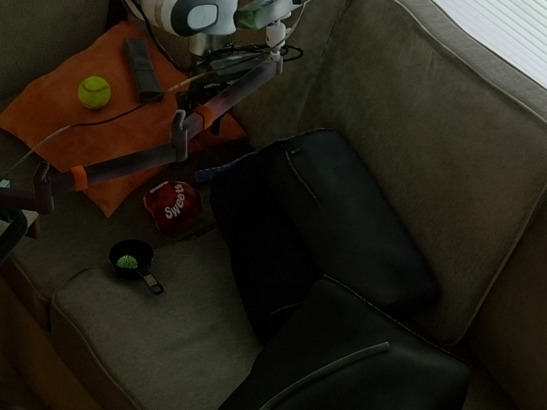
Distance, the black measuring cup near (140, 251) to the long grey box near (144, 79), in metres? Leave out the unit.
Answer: 0.38
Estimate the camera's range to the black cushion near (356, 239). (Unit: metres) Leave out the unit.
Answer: 2.59
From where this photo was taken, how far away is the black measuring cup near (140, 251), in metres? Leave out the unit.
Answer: 2.82
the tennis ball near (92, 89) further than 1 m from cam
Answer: Yes.
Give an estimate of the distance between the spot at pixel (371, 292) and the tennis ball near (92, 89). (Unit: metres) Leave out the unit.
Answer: 0.74
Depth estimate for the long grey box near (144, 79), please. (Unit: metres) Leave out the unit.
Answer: 2.97
